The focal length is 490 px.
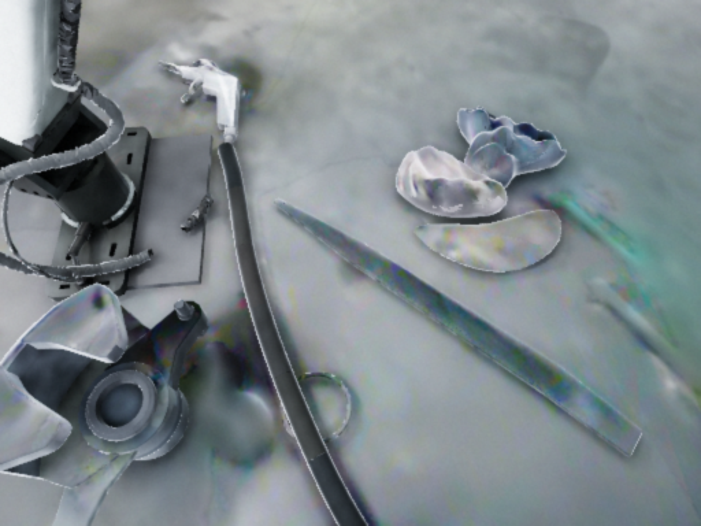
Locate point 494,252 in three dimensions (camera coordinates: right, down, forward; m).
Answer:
(0.133, -0.009, 0.446)

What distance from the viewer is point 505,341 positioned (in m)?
0.41

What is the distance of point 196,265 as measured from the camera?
451 millimetres

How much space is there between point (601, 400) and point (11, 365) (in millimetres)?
416

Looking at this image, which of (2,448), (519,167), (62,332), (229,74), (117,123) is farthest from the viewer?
(229,74)

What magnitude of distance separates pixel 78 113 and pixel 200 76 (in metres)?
0.19

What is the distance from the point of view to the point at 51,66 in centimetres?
30.8

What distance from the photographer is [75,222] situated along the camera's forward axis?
1.491 ft

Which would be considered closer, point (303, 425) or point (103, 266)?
point (303, 425)

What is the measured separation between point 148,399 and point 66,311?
0.262ft

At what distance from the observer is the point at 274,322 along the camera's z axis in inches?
16.38

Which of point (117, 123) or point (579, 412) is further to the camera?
point (579, 412)

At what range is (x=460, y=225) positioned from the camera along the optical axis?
45.4 cm

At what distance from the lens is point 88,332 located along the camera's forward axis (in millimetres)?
300

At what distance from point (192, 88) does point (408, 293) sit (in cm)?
35.2

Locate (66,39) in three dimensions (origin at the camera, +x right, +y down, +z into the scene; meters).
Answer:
(-0.167, -0.132, 0.285)

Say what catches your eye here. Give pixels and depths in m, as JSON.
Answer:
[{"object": "black hose", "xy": [248, 263], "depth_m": 0.439}, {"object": "flat pale crescent", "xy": [534, 236], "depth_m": 0.448}, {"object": "flat tapered blade", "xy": [592, 417], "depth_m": 0.378}, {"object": "spray gun", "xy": [211, 81], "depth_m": 0.561}]

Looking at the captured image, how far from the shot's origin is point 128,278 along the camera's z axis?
17.51 inches
